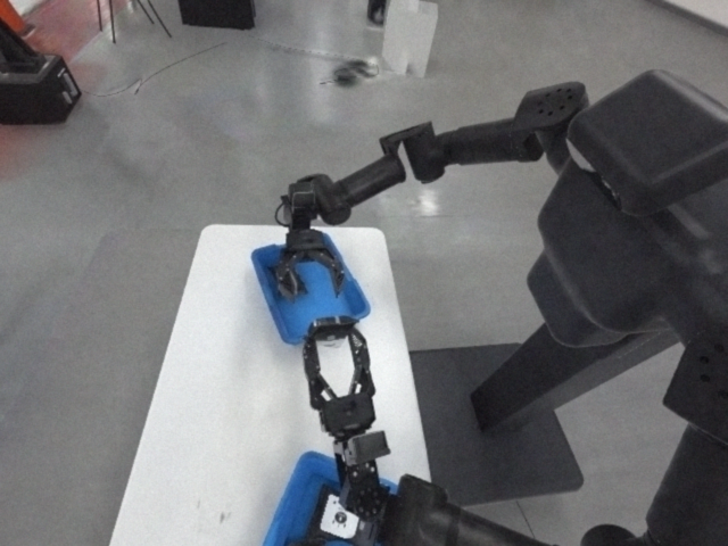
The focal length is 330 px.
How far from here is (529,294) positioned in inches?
80.84

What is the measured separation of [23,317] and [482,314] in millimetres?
2341

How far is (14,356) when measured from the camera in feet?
4.889

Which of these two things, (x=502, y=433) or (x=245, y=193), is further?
(x=245, y=193)

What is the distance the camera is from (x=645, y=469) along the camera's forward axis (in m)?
1.493

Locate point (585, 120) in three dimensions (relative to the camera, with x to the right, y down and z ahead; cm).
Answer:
(26.3, -18.2, 39.7)

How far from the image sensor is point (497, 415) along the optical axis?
3.704ft

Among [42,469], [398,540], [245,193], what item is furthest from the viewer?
[245,193]

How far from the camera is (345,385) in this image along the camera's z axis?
81.6cm

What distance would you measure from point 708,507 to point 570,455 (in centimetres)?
107.6

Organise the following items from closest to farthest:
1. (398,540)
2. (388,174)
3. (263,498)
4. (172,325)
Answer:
(398,540)
(263,498)
(388,174)
(172,325)

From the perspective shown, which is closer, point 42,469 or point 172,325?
point 42,469

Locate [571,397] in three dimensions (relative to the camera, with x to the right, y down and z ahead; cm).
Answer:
(59.8, 35.9, 96.3)

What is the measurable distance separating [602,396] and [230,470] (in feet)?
5.905

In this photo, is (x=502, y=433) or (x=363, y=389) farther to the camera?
(x=502, y=433)

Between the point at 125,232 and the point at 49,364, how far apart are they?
2.715 ft

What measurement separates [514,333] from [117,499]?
75.53 inches

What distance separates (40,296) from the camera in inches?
66.27

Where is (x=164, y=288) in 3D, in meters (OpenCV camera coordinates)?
(-1.071, 0.082, 1.792)

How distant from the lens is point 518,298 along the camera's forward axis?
2021 millimetres

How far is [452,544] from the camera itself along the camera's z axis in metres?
0.434

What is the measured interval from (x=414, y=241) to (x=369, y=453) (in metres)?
1.910

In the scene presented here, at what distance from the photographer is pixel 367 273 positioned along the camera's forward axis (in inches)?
40.95
